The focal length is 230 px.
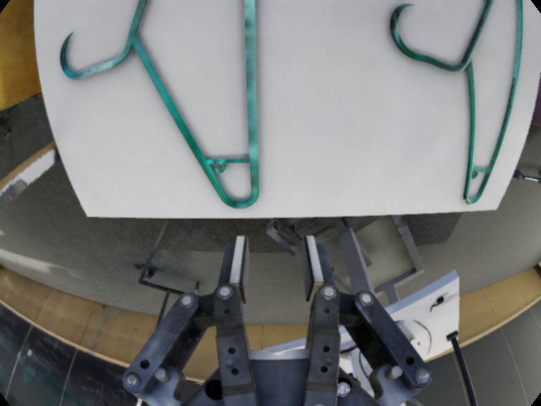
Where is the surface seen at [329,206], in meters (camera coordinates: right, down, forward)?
(0.074, 0.005, 0.280)

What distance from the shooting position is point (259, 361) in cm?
7.6

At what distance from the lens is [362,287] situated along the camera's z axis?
0.77m

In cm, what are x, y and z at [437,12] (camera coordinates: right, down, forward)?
(17.7, -20.1, 13.1)

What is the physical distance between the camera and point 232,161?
23.6cm

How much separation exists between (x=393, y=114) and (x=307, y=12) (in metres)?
0.14

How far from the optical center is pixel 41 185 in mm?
1079

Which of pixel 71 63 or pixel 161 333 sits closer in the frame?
pixel 161 333

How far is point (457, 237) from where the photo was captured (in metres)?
1.40

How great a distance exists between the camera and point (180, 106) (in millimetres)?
205

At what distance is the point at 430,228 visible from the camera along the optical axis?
52.30 inches

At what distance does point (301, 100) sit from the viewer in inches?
8.04

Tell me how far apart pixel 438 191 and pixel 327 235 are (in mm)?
785

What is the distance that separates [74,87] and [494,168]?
23.82 inches

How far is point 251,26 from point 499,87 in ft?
1.07

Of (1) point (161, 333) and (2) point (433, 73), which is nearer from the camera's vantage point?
(1) point (161, 333)

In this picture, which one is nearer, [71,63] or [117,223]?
[71,63]
